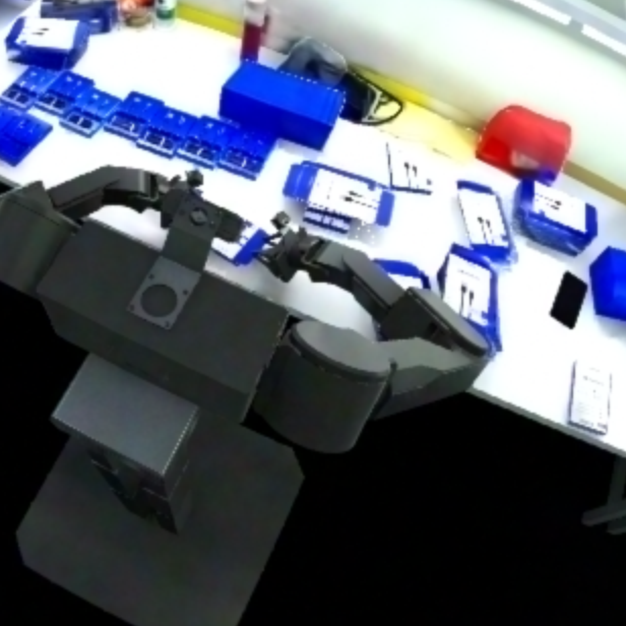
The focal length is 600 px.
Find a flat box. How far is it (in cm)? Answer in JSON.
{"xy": [362, 196], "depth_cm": 133.9}
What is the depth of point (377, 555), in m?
1.64
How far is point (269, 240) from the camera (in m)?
1.26
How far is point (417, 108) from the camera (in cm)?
158.0
